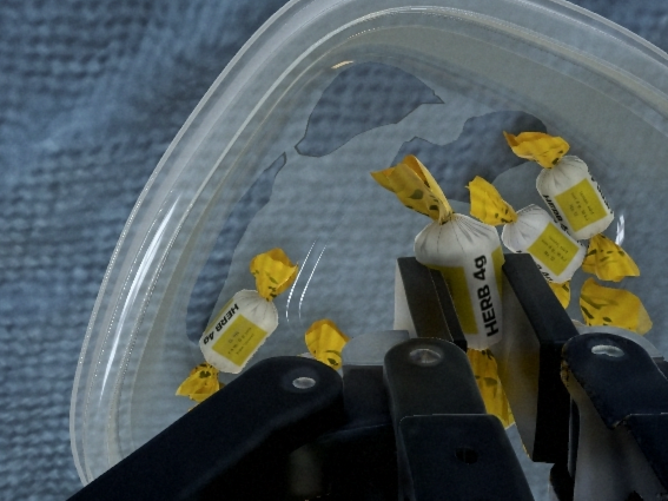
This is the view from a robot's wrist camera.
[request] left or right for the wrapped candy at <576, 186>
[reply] right
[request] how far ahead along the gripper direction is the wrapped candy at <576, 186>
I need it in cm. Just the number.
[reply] 8.7
